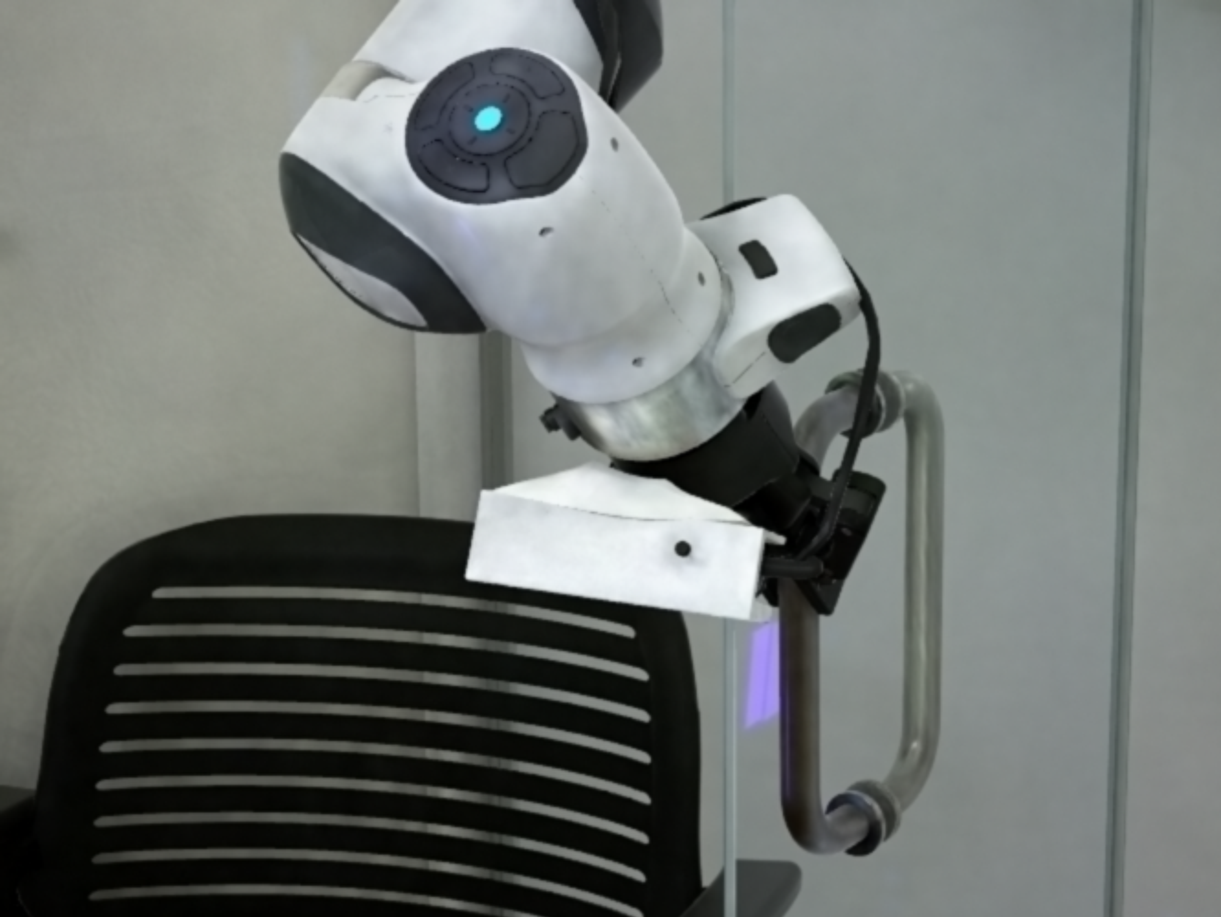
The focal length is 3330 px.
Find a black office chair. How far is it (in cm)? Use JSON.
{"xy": [61, 804], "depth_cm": 224.0}
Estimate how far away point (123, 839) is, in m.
2.26
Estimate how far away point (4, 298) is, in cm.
225.7
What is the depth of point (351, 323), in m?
2.40
